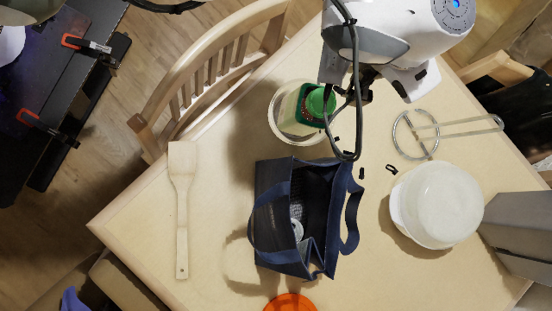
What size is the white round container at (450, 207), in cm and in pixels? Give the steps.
Actual span ~ 19.3 cm
Opposite edges: (420, 164), (459, 242)
Span in pixels = sqrt((459 - 420)**2 + (242 - 164)**2) = 87 px
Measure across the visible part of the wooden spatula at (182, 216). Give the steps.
Actual span ~ 30.1 cm
Opposite edges: (182, 141), (182, 279)
Span in pixels = 279 - 141 = 138 px
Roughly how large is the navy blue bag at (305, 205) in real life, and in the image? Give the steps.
Actual span ~ 21.9 cm
Opposite edges: (298, 277), (310, 159)
Span in pixels = sqrt((310 - 298)**2 + (277 - 159)**2) = 119 px
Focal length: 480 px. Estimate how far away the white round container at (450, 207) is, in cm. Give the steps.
Depth = focal length * actual span / span in pixels = 480 * 19.3 / 87 = 106.5 cm
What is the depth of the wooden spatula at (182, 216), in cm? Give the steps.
Depth = focal length * actual span / span in pixels = 480 * 30.1 / 138 = 104.7 cm
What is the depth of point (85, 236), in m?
1.727
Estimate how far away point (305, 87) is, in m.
0.965
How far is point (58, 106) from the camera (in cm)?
104.2
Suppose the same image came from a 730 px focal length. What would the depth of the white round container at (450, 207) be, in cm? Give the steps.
Depth = focal length * actual span / span in pixels = 730 * 19.3 / 87 = 161.9 cm
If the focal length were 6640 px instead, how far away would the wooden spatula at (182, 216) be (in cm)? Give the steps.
Depth = focal length * actual span / span in pixels = 6640 * 30.1 / 138 = 1448.3 cm
